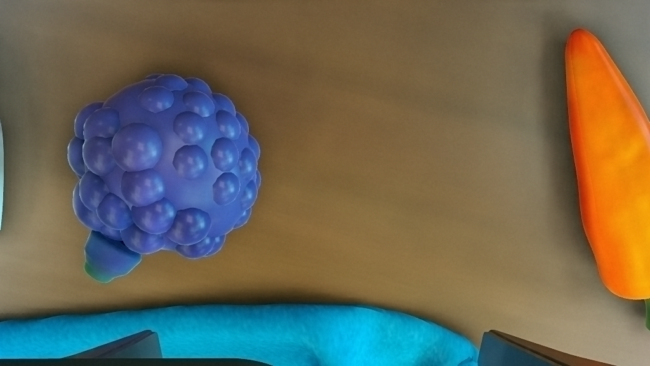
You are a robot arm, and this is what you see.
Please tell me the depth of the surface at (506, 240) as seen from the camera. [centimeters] 26
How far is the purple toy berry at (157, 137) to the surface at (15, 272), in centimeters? 11
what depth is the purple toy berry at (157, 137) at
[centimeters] 19
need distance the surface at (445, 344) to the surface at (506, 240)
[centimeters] 5
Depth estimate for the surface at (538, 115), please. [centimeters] 23
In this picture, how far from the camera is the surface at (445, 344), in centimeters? 26
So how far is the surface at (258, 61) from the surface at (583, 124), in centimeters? 10
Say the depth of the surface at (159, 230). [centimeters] 20
